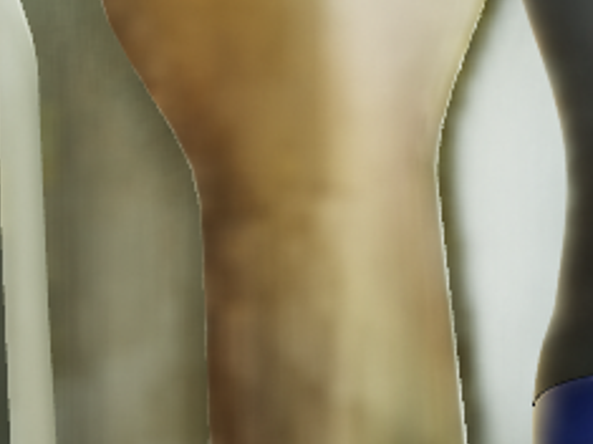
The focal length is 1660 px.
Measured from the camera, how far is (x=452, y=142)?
0.143 m

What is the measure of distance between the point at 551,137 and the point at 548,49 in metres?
0.025

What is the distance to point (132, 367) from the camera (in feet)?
0.472

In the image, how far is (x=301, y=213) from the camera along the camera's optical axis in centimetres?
13.5

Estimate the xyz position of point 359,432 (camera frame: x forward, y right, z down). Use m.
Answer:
(0.126, 0.005, 0.016)

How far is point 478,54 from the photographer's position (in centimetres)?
14.6

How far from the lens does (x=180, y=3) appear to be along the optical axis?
0.497 feet

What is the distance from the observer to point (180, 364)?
14.3 centimetres

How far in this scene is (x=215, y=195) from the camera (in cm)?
14.0

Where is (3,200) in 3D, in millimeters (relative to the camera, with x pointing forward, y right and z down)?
(136, -23, -2)

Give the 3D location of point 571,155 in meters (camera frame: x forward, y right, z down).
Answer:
(0.113, 0.019, -0.005)

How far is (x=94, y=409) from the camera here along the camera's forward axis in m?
0.143

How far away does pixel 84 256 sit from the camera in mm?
150
